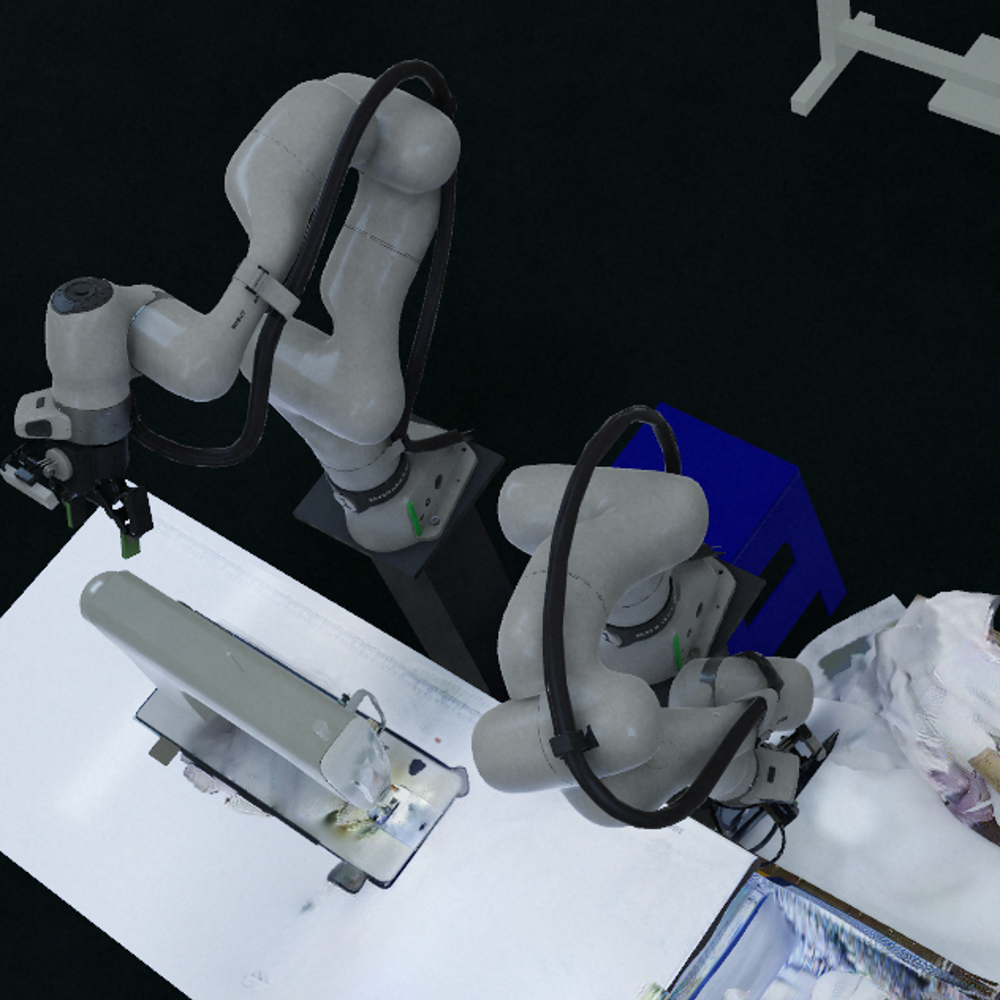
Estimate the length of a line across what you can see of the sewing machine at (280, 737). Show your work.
Real span ≈ 49.4 cm
Endpoints: (89, 606), (395, 817)
Apparent span = √((395 − 89)² + (817 − 606)²) = 372 px
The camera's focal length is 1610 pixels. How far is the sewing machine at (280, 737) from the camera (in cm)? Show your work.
Depth = focal length × real span ÷ apparent span = 1610 × 49.4 ÷ 372 = 213.8 cm
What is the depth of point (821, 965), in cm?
207.3
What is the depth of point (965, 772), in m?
2.254
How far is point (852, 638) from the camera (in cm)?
252.5
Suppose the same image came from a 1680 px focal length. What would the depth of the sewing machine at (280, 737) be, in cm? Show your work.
Depth = focal length × real span ÷ apparent span = 1680 × 49.4 ÷ 372 = 223.1 cm
